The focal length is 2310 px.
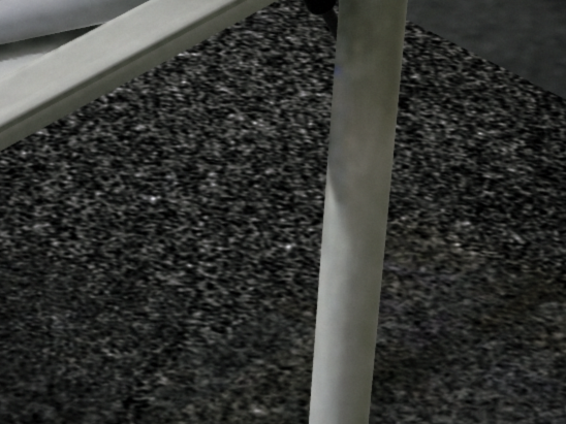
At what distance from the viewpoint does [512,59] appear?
7.199 ft

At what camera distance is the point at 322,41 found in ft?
7.23

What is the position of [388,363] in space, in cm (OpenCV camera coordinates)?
(8.4, 12.0, 183.0)

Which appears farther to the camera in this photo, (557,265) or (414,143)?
(414,143)

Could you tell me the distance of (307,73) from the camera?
2.16m

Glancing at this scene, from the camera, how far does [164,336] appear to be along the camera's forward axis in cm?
184.3

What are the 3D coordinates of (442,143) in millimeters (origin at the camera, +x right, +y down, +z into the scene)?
(143, -61, 2076)

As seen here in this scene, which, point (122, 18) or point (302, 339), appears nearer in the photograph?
point (122, 18)

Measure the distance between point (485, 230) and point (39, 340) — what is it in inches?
15.88

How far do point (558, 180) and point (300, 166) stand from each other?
0.23m

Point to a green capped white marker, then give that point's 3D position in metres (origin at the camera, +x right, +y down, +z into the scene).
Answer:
(39, 17), at (-0.101, -0.081, 0.959)

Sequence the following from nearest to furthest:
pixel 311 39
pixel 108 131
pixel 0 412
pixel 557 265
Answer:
pixel 0 412 < pixel 557 265 < pixel 108 131 < pixel 311 39

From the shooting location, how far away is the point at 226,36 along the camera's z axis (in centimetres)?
220.2

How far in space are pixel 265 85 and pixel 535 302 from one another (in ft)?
1.24

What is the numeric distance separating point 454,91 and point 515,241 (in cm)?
23.0

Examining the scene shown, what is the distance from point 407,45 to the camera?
2204mm

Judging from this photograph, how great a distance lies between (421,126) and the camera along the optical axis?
2097 millimetres

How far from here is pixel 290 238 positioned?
1953 millimetres
